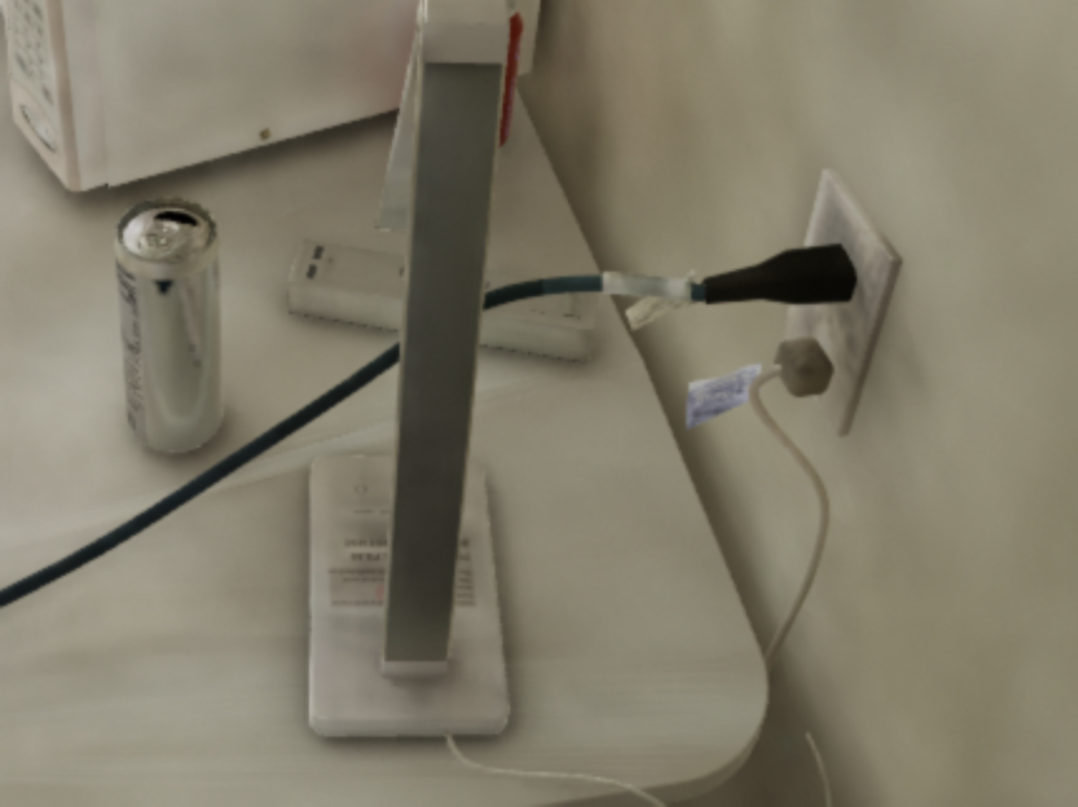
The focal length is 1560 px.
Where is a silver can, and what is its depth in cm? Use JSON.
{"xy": [174, 230], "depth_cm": 84.8}
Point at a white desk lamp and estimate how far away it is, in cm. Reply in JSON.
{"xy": [415, 607], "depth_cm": 77.0}
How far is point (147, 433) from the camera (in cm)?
91.5
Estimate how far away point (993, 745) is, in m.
0.693
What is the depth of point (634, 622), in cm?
85.4
